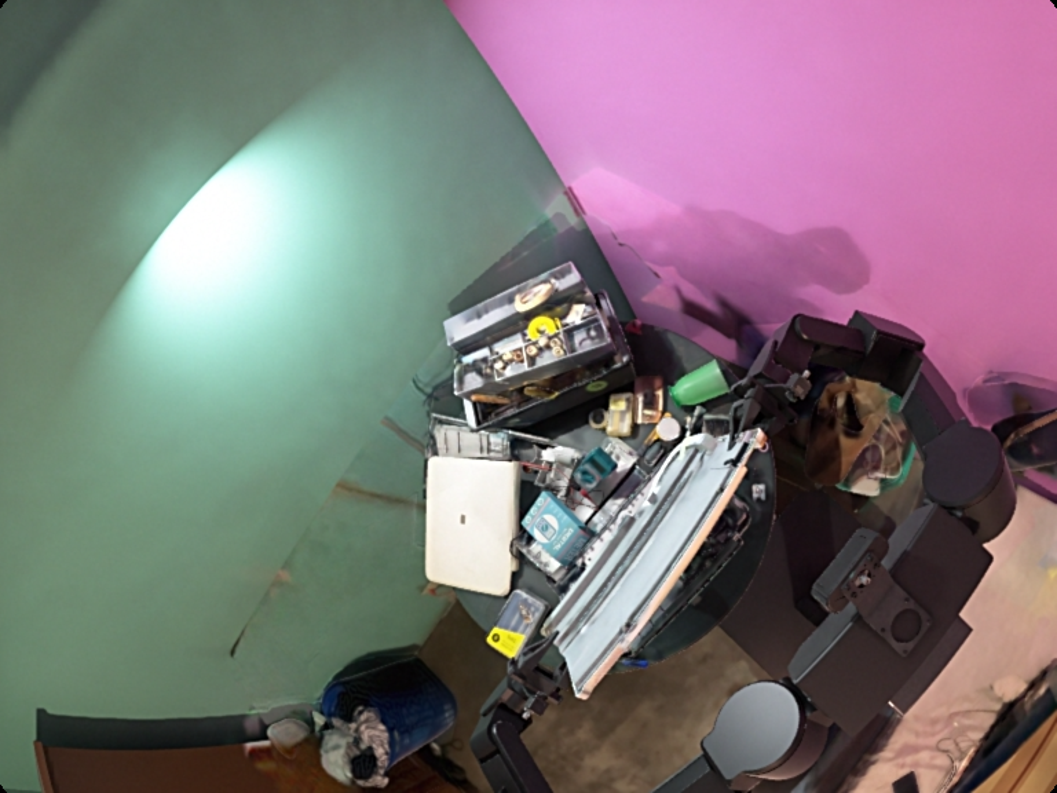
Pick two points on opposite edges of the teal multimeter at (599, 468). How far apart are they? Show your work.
True span ≈ 12.2 cm
Edges: (580, 494), (611, 453)
Span in pixels = sqrt((611 - 580)^2 + (494 - 453)^2) = 51 px
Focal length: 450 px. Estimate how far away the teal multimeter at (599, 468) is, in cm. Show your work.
Distance from the camera = focal length * true span / span in pixels = 450 * 12.2 / 51 = 107.6 cm
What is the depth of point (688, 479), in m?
0.662
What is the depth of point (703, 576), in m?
0.788
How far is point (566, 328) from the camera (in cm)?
102.0
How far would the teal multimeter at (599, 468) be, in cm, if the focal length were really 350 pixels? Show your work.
Distance from the camera = focal length * true span / span in pixels = 350 * 12.2 / 51 = 83.7 cm
